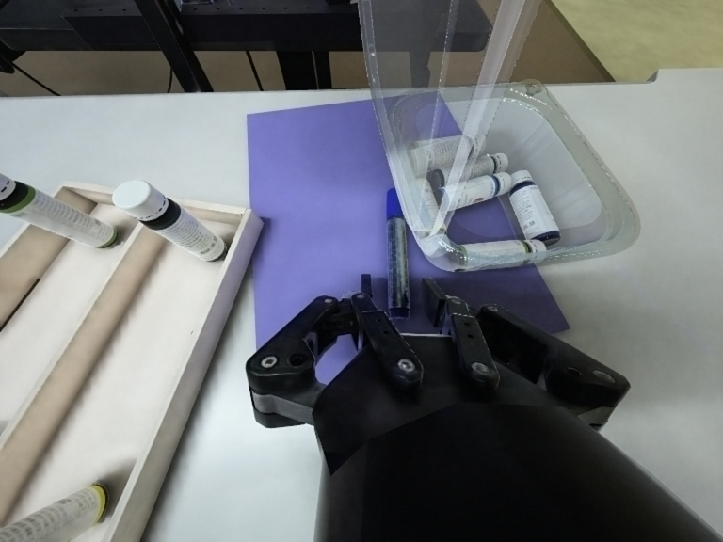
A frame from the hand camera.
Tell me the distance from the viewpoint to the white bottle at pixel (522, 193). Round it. 20 cm
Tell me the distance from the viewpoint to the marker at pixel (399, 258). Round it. 18 cm
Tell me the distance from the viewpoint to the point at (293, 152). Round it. 25 cm
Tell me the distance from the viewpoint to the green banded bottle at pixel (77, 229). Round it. 17 cm
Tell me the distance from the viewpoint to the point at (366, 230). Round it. 21 cm
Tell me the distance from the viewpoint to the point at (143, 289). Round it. 18 cm
